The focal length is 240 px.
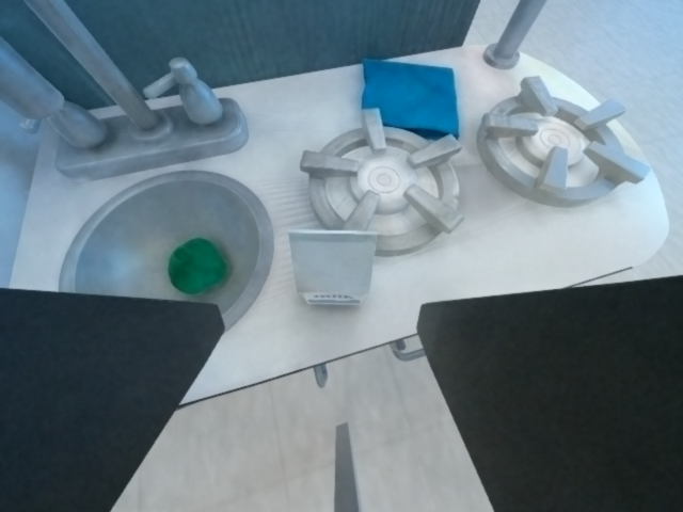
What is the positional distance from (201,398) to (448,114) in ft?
1.046

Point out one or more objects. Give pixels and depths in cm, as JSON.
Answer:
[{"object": "green pepper", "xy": [194, 259], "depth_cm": 21.5}, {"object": "spout", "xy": [53, 12], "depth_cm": 13.6}, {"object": "milk carton", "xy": [336, 259], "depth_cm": 11.1}, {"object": "tap handle", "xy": [202, 110], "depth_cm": 20.0}]

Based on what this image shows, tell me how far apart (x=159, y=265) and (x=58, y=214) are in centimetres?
8.1

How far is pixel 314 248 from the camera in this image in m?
0.107

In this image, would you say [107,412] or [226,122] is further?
[226,122]

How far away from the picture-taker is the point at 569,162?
8.29 inches

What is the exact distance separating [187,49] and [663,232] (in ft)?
1.539

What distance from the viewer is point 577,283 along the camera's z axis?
0.184m

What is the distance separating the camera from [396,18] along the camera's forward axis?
0.253 m

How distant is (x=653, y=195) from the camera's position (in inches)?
8.45

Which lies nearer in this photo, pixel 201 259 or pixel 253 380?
pixel 253 380

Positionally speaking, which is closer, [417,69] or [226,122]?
[226,122]

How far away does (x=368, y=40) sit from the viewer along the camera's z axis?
0.265 m

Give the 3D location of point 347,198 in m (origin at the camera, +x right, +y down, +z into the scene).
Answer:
(0.005, -0.049, 0.203)

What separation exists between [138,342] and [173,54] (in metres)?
0.316

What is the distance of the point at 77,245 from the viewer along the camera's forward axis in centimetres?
18.7

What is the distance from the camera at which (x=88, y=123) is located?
0.190 metres

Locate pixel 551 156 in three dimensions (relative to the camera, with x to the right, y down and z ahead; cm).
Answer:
(17.7, -8.4, 19.8)
